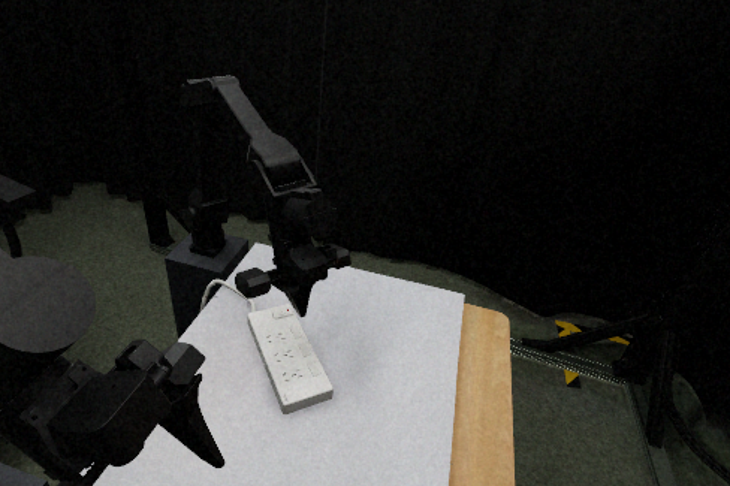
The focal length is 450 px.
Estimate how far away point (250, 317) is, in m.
0.852
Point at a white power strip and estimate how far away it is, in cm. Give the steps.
Position in the image: (290, 346)
Endpoints: (263, 365), (312, 346)
Size in pixels = sqrt((312 - 263)**2 + (365 - 346)**2) = 53 px
True size ~ 9.3 cm
Distance from the camera = focal length * true size / size in pixels = 450 * 9.3 / 53 = 79.0 cm
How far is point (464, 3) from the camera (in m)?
1.545
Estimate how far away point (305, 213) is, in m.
0.610
